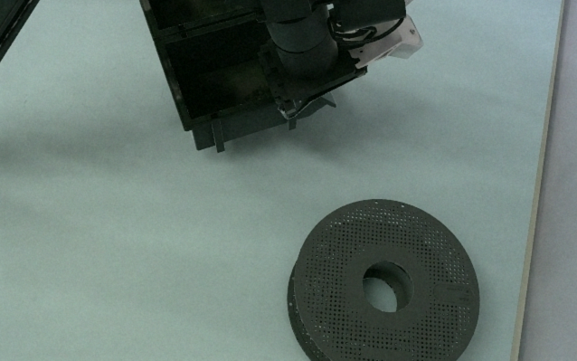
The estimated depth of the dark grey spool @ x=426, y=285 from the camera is 667 mm.
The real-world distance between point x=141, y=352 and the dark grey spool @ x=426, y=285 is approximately 313 mm.
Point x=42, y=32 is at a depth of 826 mm.
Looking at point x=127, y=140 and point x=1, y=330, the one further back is point x=127, y=140.
